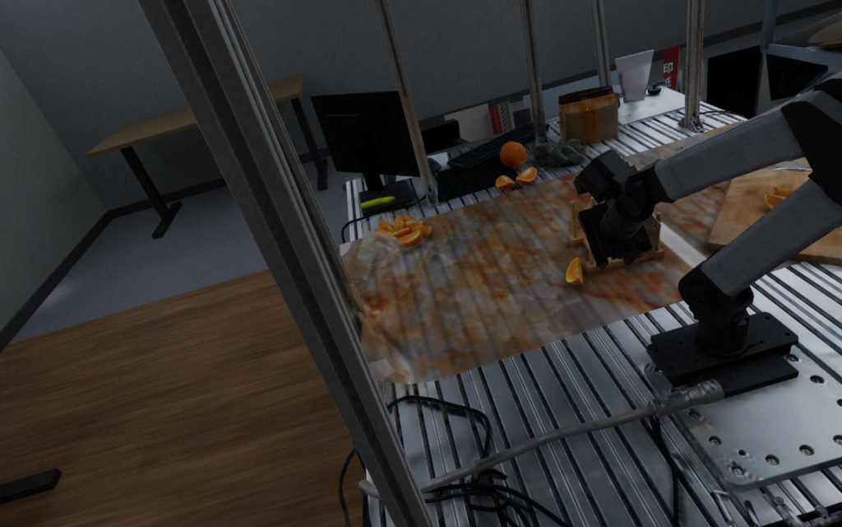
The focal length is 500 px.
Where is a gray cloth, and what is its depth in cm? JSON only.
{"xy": [561, 150], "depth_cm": 149.8}
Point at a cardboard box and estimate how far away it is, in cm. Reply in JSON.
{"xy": [602, 114], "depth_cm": 150.2}
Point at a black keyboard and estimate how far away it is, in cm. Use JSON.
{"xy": [484, 156], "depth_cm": 161.3}
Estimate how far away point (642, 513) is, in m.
0.627
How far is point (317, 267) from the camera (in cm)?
30.6
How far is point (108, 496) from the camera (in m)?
1.830
